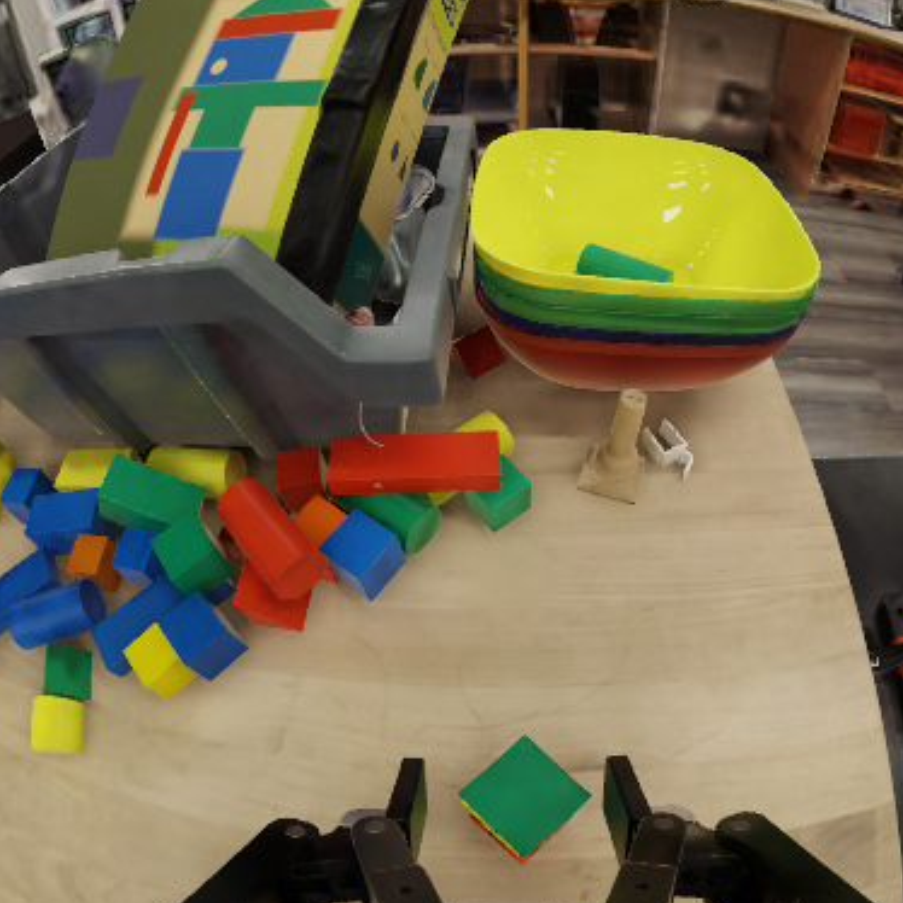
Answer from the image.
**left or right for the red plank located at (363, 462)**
I'm going with left.

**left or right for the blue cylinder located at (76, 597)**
I'm going with left.

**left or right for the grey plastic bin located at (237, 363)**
I'm going with left.

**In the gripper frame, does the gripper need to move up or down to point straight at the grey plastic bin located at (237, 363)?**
The gripper should go up.

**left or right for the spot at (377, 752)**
I'm going with left.

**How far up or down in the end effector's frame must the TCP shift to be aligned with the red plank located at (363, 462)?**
It's 104 mm up.

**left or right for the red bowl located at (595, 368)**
I'm going with right.

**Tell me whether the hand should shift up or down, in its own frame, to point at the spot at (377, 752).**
Move the gripper down.

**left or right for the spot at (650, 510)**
I'm going with right.

